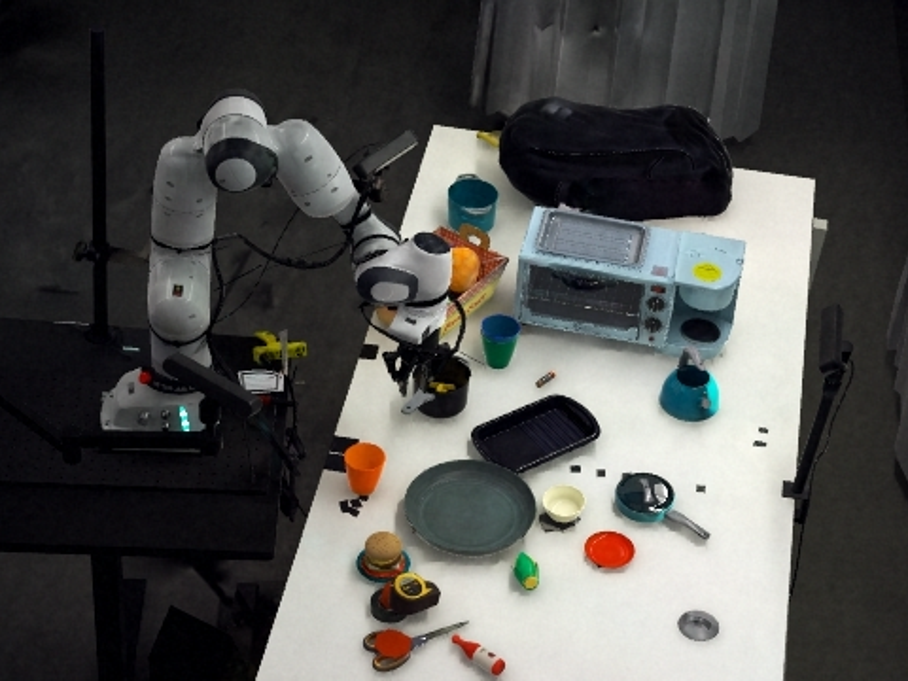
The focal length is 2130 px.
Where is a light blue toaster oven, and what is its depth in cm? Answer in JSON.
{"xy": [661, 309], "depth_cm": 438.4}
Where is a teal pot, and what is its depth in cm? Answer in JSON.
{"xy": [464, 199], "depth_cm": 479.5}
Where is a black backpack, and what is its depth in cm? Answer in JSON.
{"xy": [666, 144], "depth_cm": 479.2}
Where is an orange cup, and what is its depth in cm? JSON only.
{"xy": [360, 456], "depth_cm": 408.2}
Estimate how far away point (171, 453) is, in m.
4.076
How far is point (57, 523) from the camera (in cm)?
393.1
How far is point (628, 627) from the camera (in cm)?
387.2
